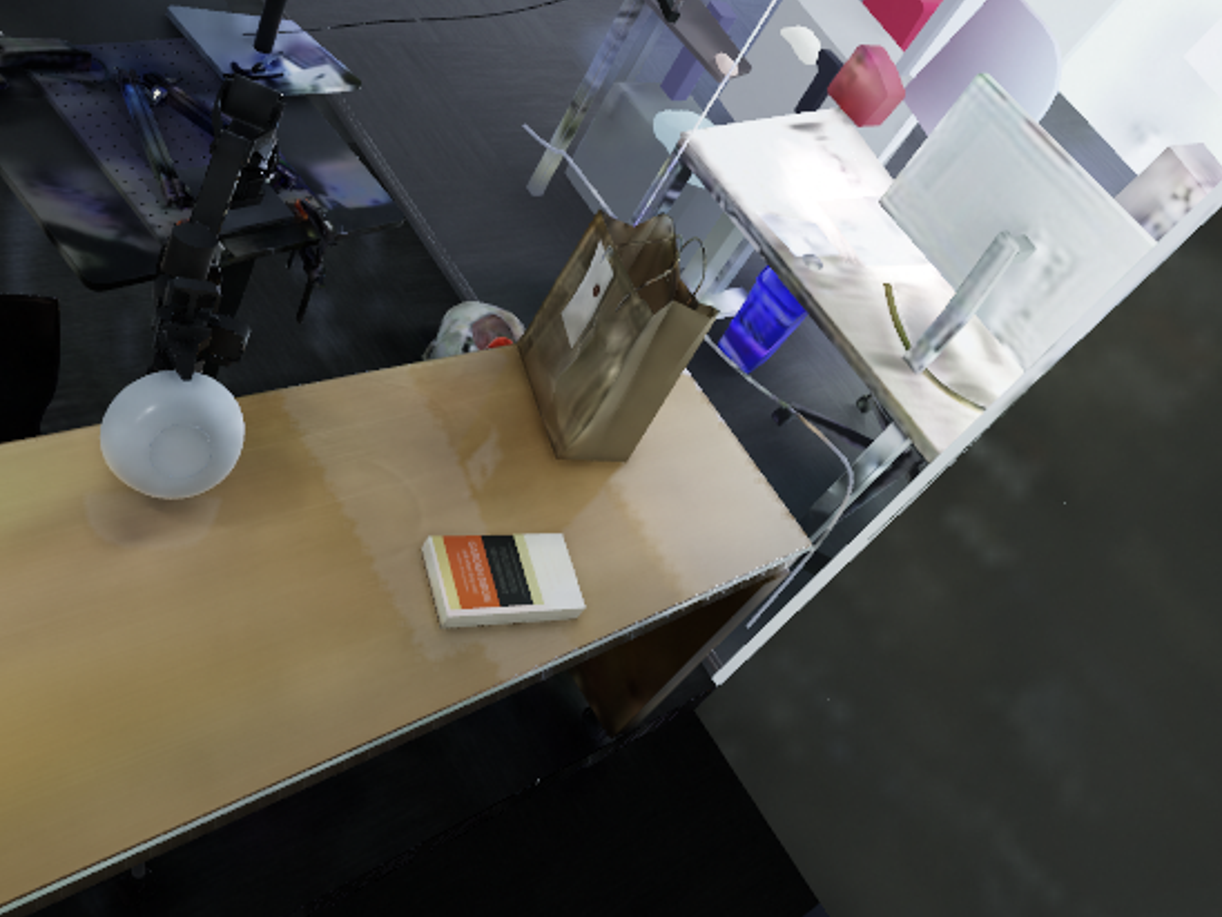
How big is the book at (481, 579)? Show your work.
True span ≈ 21.9 cm
Edges: (428, 583), (575, 572)
Span in the image = √((575 − 428)² + (583 − 572)²) = 147 px
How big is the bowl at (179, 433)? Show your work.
True span ≈ 16.1 cm
Edges: (171, 370), (171, 499)
Span in the image = 499 − 370 = 129 px
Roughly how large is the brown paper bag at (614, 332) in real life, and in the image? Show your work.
True span ≈ 39.5 cm
Edges: (548, 441), (675, 233)
Span in the image = √((675 − 548)² + (441 − 233)²) = 244 px
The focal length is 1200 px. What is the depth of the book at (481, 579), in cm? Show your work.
Depth = focal length × true span ÷ span in the image = 1200 × 21.9 ÷ 147 = 178.8 cm
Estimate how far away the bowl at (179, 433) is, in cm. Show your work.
Depth = focal length × true span ÷ span in the image = 1200 × 16.1 ÷ 129 = 149.8 cm
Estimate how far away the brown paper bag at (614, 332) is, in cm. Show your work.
Depth = focal length × true span ÷ span in the image = 1200 × 39.5 ÷ 244 = 194.3 cm
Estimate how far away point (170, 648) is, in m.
1.435
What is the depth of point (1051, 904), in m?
2.234
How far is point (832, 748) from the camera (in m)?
2.528
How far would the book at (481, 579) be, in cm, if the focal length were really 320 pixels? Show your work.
Depth = focal length × true span ÷ span in the image = 320 × 21.9 ÷ 147 = 47.7 cm
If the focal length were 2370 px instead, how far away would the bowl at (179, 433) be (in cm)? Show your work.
Depth = focal length × true span ÷ span in the image = 2370 × 16.1 ÷ 129 = 295.8 cm
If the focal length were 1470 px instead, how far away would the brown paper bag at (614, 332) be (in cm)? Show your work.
Depth = focal length × true span ÷ span in the image = 1470 × 39.5 ÷ 244 = 238.0 cm
